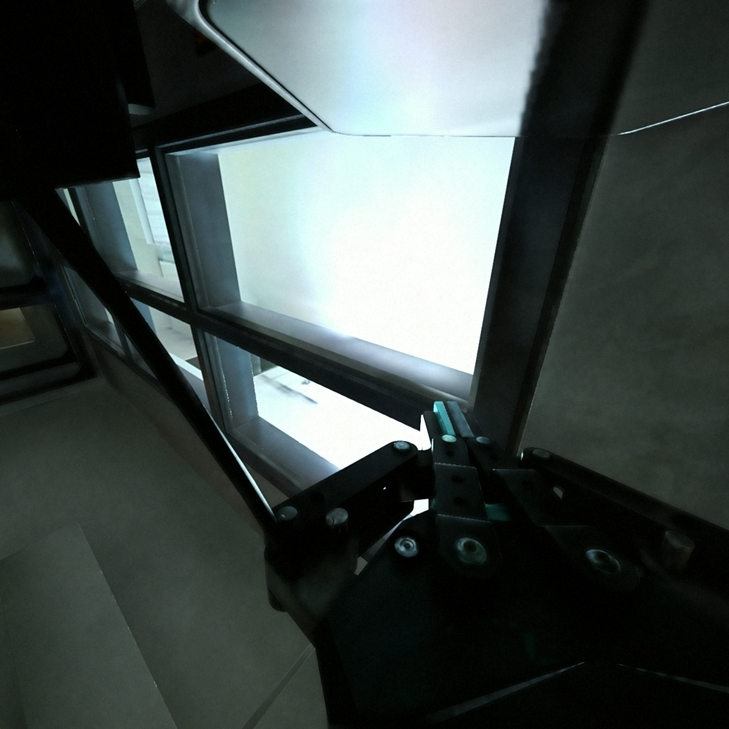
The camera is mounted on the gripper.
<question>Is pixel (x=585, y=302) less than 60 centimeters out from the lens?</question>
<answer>Yes</answer>
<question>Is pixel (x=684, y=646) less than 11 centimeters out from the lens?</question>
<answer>Yes</answer>
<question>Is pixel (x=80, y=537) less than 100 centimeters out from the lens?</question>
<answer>No</answer>
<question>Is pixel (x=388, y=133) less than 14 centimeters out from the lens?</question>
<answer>No</answer>
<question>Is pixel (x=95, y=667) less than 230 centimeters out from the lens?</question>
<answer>Yes</answer>
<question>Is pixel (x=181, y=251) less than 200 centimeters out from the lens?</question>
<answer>Yes</answer>
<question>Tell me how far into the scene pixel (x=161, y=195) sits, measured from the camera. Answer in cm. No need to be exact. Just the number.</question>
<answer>95</answer>
